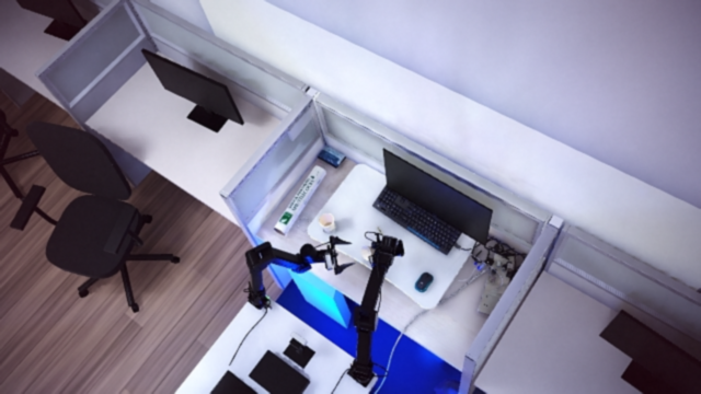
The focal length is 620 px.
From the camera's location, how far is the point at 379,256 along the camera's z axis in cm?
245.1

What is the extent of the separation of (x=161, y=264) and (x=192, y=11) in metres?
1.620

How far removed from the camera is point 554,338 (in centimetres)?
264.9

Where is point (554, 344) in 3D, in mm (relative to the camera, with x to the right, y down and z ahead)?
(867, 626, 2639)

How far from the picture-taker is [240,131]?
131.63 inches

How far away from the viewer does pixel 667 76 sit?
1562 mm

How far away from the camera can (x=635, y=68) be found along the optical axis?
1605 mm

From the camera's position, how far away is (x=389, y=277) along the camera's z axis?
2.803 meters

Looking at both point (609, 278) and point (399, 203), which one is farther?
point (399, 203)

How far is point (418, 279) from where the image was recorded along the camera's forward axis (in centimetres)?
275.2

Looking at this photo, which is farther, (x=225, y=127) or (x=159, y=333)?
(x=159, y=333)

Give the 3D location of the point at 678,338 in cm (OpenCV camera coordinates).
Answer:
(133.4, 57.7, 252.8)

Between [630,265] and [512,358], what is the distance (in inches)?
25.35

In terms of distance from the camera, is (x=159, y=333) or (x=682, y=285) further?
(x=159, y=333)

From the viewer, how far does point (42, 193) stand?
3.397 m

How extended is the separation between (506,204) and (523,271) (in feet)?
0.992

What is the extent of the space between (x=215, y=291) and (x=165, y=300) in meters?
0.306
